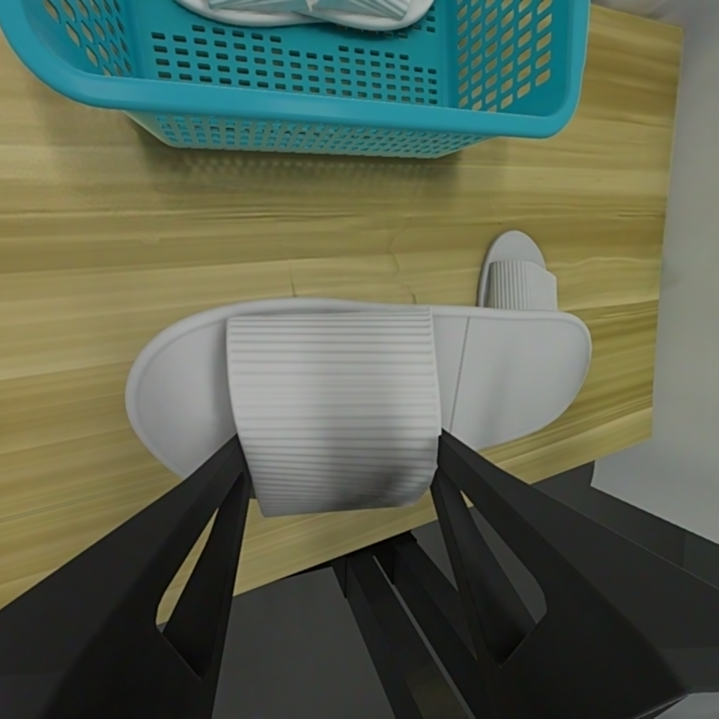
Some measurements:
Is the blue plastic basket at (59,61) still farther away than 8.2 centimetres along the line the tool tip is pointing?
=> yes
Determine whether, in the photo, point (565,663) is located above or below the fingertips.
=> below
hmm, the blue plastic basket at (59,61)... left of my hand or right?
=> left
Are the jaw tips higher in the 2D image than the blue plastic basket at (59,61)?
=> no
